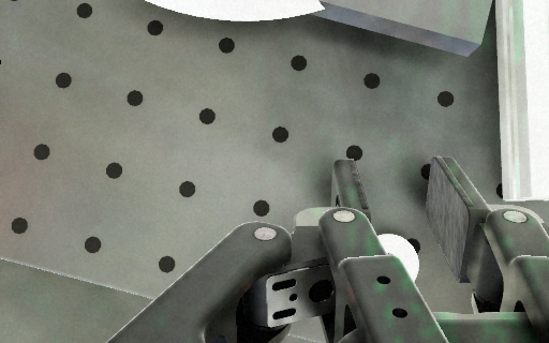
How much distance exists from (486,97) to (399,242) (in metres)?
0.06

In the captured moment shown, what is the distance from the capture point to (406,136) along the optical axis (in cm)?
17.8

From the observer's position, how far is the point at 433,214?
0.16 metres

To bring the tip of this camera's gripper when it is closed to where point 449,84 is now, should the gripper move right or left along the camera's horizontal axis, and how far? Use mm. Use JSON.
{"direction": "right", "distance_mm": 22}

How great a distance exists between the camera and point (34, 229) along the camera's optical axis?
177 millimetres

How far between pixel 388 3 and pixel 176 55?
73mm

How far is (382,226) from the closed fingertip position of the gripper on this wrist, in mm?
15

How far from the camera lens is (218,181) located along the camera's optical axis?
178mm

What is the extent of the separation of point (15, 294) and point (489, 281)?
0.15 meters

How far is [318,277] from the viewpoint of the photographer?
0.397 feet

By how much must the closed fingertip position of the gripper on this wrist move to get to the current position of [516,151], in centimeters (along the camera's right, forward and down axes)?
(4.1, 0.2, -1.1)

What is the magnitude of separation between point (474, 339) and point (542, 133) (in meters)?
0.09

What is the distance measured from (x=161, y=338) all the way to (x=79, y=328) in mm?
108

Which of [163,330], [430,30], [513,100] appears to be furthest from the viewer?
[513,100]

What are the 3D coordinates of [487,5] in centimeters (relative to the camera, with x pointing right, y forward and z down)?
(5.9, 14.9, -4.6)

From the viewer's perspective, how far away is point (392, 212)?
17.6cm

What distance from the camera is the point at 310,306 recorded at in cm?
12.3

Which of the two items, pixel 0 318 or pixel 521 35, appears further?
pixel 0 318

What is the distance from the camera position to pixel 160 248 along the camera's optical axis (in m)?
0.18

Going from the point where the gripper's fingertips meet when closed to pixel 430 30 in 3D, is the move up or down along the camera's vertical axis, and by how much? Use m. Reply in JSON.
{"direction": "up", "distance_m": 0.043}

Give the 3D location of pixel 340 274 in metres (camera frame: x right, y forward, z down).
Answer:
(0.013, 0.104, 0.020)

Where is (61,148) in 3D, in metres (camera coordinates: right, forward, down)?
(-0.071, 0.180, -0.008)

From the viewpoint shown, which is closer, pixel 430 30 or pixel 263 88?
pixel 430 30

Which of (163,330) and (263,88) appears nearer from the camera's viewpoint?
(163,330)

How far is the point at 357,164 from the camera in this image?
17.8 cm

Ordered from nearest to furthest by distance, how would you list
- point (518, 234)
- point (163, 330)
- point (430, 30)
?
point (163, 330)
point (518, 234)
point (430, 30)

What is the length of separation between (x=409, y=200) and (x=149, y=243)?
86 millimetres
